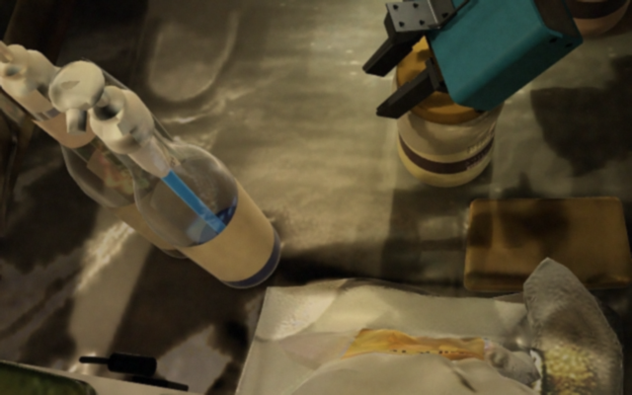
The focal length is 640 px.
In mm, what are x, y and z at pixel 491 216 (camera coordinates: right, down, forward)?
(172, 19, 625)

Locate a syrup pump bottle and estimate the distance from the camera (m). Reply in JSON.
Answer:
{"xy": [211, 208], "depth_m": 0.487}

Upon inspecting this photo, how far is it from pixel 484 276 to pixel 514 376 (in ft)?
0.604

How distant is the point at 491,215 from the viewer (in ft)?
2.050

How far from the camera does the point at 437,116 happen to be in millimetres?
536

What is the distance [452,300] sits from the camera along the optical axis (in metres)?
0.576

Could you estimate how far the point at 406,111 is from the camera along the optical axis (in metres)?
0.543

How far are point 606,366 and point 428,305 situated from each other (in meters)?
0.152

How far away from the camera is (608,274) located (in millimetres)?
587

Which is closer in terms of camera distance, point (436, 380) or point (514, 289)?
point (436, 380)

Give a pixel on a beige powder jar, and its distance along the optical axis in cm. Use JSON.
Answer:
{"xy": [431, 145], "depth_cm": 58.6}

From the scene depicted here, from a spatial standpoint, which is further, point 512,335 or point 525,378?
point 512,335

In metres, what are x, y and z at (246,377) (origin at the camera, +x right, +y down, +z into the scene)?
(-0.066, 0.171, 0.605)

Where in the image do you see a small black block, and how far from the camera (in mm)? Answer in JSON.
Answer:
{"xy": [119, 360], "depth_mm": 499}

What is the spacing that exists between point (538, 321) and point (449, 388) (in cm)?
22.1

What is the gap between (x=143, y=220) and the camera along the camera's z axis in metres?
0.579

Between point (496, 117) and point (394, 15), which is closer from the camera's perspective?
point (394, 15)

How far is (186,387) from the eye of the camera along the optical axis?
1.650 feet

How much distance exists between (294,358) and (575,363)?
22.2 cm

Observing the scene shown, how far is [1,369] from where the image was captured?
0.250 m
